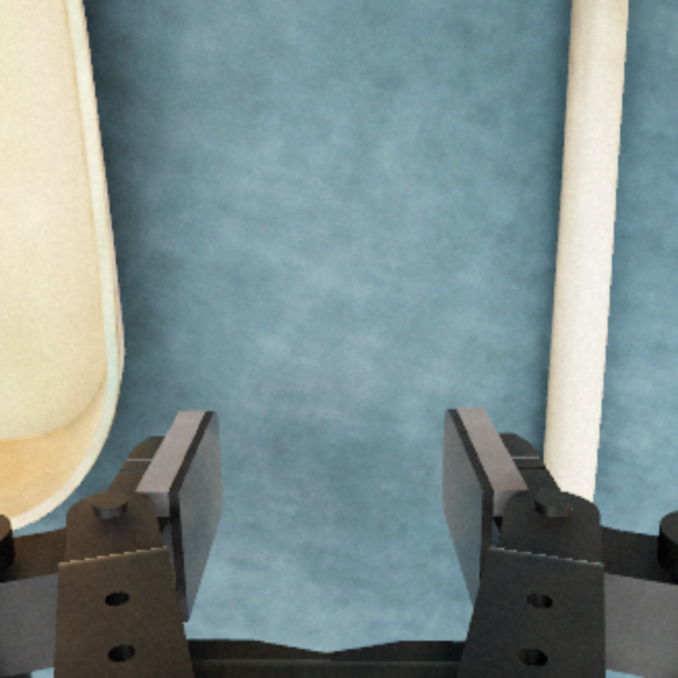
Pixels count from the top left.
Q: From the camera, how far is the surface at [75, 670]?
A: 7.1 cm
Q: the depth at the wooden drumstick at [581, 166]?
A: 23.2 cm
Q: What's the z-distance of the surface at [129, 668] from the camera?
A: 7.1 cm
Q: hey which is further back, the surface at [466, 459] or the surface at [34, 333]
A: the surface at [34, 333]
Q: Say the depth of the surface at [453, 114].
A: 24.1 cm
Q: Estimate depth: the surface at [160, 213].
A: 23.7 cm
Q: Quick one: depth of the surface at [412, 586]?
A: 25.7 cm
